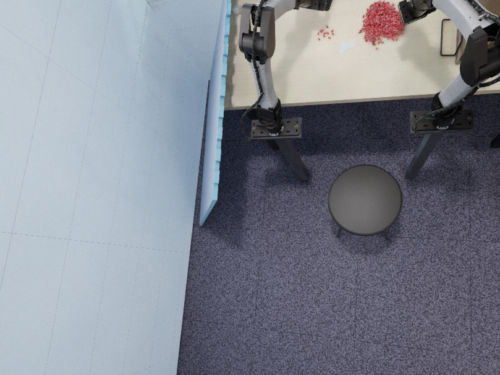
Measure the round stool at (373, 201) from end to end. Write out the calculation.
Real size ≈ 33.7 cm
Opposite edges: (327, 199), (402, 203)
Size in the image = √((402 - 327)² + (203 - 199)²) = 75 px
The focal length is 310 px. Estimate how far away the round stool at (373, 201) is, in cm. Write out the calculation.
Distance = focal length × real size / size in the image = 310 × 33.7 / 75 = 139.3 cm
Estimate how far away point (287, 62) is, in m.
1.303
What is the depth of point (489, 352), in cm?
162.1
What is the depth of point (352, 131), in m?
1.961
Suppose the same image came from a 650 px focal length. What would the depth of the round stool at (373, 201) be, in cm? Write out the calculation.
Distance = focal length × real size / size in the image = 650 × 33.7 / 75 = 292.1 cm
